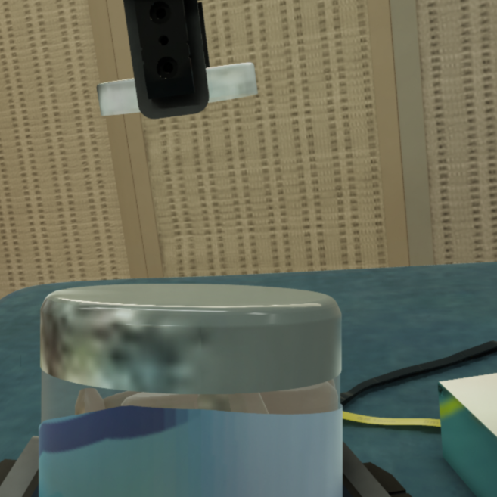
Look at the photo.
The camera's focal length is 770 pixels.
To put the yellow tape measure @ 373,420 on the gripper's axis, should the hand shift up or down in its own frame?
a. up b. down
b. down
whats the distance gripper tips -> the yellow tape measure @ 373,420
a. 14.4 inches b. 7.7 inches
a. 14.4 inches
